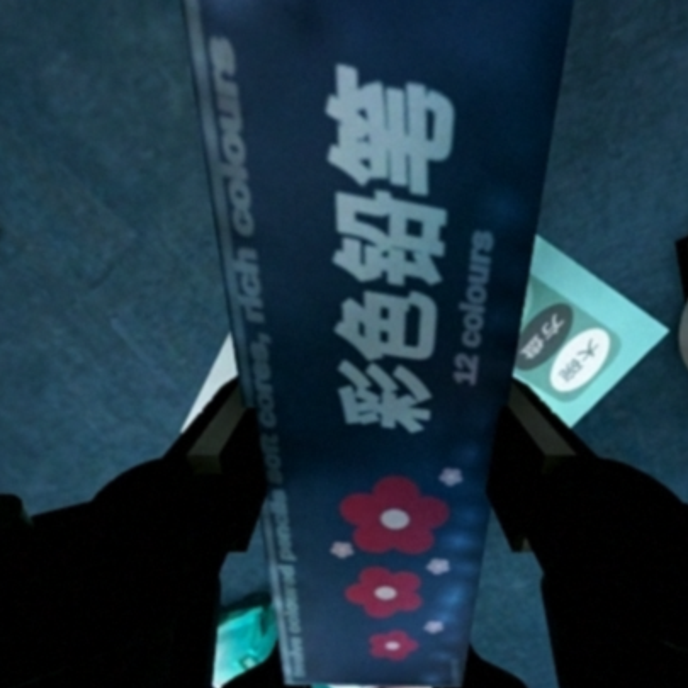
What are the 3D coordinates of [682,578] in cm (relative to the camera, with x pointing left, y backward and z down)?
(-3.4, -3.0, 2.3)

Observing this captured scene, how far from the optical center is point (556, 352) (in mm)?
126

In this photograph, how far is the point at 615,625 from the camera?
0.099ft

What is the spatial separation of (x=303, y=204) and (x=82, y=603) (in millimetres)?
51

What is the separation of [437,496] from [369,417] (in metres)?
0.026

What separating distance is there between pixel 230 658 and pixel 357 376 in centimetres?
44.8

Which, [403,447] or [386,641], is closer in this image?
[403,447]

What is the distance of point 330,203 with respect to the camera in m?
0.044

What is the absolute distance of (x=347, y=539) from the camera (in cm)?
7.5

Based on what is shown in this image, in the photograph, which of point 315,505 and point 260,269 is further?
point 315,505

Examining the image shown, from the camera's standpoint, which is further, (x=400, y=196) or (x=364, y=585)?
(x=364, y=585)

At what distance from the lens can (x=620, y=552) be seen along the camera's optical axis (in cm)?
3.3

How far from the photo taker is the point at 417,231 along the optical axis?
4.5 centimetres

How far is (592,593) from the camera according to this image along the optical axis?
0.135ft

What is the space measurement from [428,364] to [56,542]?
0.188 ft

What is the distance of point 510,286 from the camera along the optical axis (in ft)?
0.155

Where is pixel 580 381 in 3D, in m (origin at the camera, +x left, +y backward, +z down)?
(-0.110, -0.132, 0.016)
